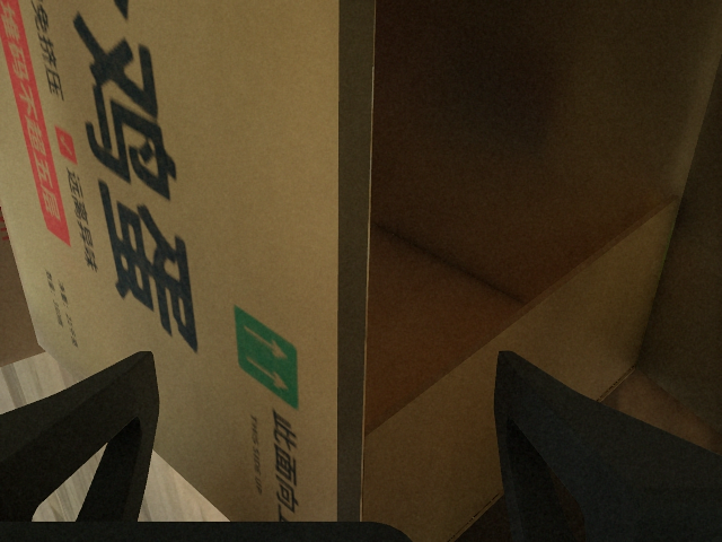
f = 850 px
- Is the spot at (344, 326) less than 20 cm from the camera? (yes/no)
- yes
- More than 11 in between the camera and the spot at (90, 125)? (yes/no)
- yes
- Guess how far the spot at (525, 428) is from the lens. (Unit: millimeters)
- 146 mm
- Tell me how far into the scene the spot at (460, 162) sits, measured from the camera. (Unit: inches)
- 26.5 in
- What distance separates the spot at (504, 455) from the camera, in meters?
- 0.163 m
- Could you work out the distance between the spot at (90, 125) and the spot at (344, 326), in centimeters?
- 32.6 cm
